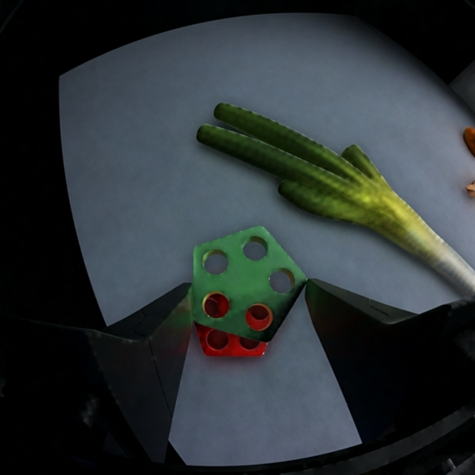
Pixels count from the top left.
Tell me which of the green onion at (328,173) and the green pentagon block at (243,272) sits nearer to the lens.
The green pentagon block

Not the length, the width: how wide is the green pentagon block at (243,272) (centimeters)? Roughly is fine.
Approximately 5 cm

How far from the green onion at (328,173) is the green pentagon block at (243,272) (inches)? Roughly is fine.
Approximately 4 in

